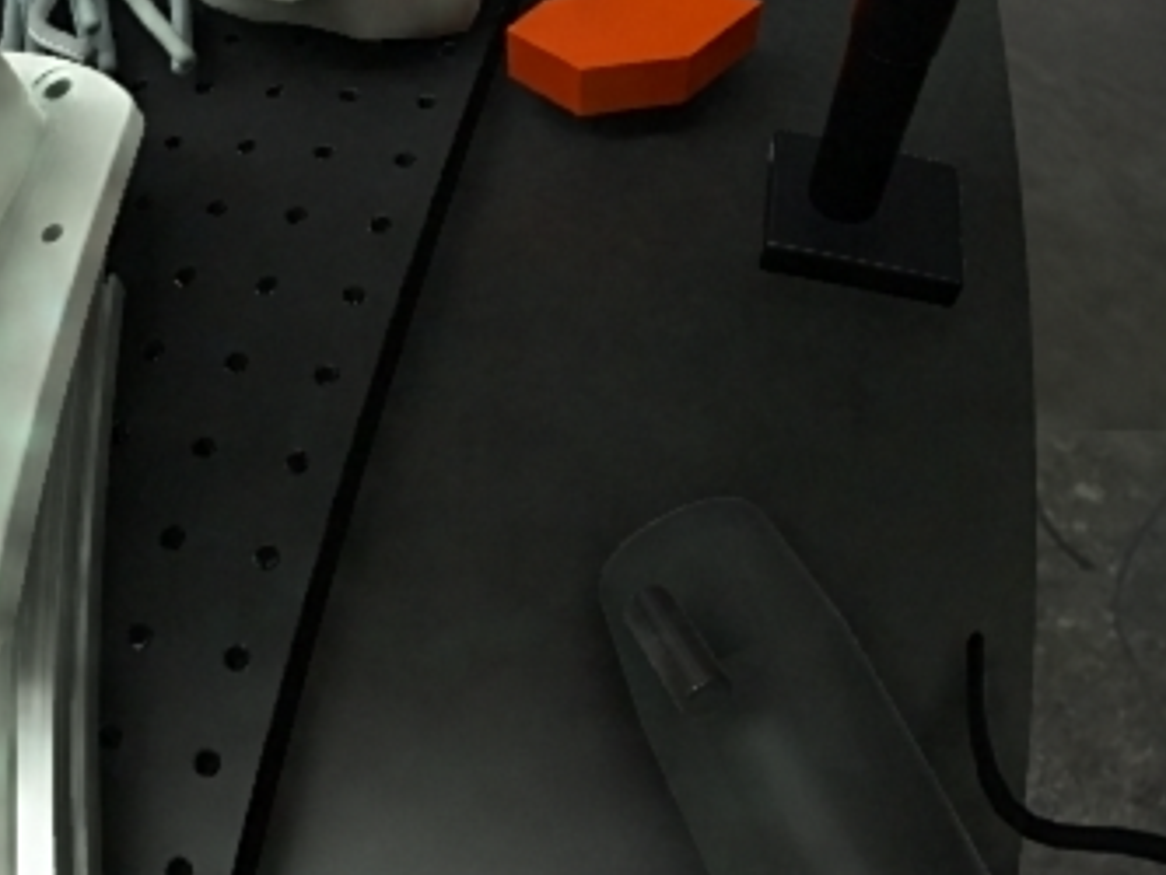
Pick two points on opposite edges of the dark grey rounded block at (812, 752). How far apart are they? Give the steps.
Actual span: about 4.8 cm
Opposite edges: (683, 817), (896, 710)
Apparent span = sqrt((896 - 683)^2 + (817 - 710)^2) = 238 px
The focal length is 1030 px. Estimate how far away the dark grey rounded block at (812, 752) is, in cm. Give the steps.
Depth = focal length * actual span / apparent span = 1030 * 4.8 / 238 = 20.8 cm
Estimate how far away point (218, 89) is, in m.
0.302
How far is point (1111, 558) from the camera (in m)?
1.162
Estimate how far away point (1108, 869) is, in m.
1.011
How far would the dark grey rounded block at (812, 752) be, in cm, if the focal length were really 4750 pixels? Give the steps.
Depth = focal length * actual span / apparent span = 4750 * 4.8 / 238 = 95.8 cm
